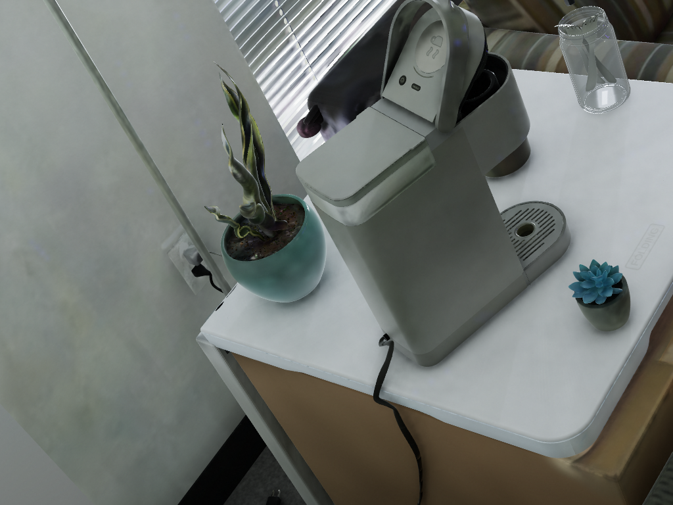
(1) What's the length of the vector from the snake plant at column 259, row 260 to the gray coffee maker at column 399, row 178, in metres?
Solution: 0.32 meters
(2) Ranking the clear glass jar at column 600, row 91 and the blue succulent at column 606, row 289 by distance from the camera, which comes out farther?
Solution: the clear glass jar
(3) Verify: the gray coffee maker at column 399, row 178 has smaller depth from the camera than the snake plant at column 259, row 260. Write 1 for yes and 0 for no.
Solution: 1
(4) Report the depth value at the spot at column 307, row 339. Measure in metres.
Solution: 1.57 meters
